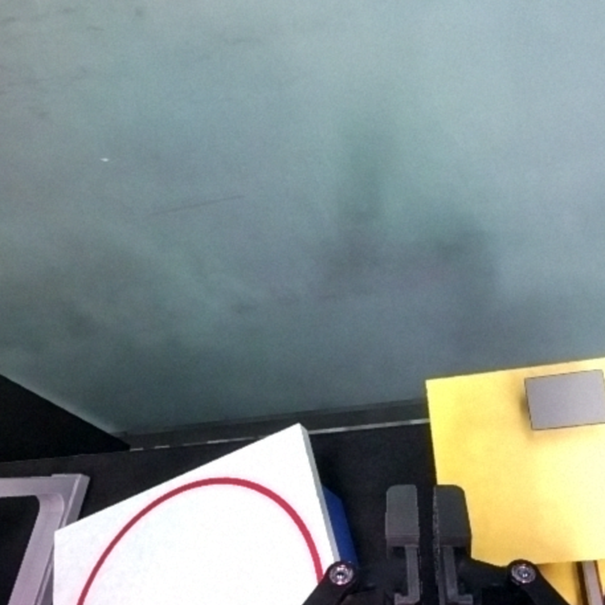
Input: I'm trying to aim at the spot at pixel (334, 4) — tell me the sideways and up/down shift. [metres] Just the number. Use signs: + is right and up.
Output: (-0.052, +0.147)
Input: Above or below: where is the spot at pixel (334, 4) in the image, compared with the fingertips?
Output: above
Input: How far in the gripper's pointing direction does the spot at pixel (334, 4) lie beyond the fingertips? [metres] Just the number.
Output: 0.388
